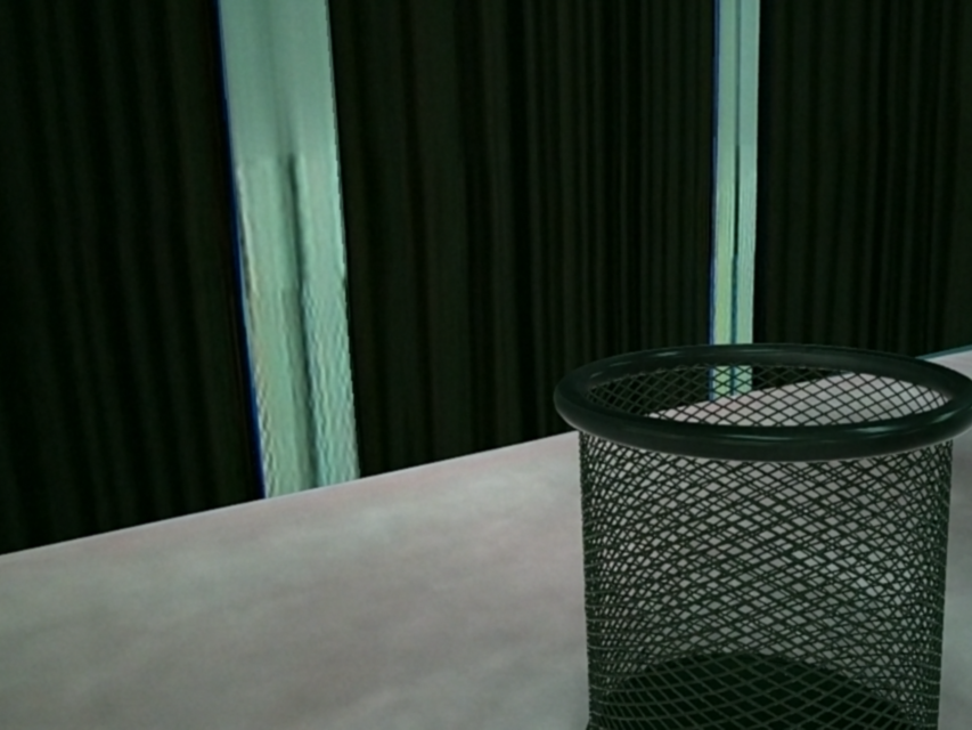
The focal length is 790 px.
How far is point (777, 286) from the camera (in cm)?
93.0
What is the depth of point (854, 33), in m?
0.892
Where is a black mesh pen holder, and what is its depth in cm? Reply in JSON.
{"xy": [724, 695], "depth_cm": 21.5}
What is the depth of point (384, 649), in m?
0.251
